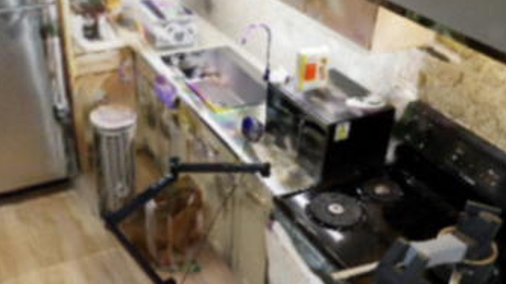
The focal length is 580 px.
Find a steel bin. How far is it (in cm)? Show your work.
Position in the image: (122, 128)
Edge pixels: (94, 164), (136, 164)
Size in the image = 136 - 94 = 42 px
Actual size ≈ 22.9 cm
Distance = focal length · actual size / size in the image = 580 · 22.9 / 42 = 316.2 cm
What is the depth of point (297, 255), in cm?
201.8
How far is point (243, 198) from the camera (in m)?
2.641
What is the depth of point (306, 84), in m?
2.437
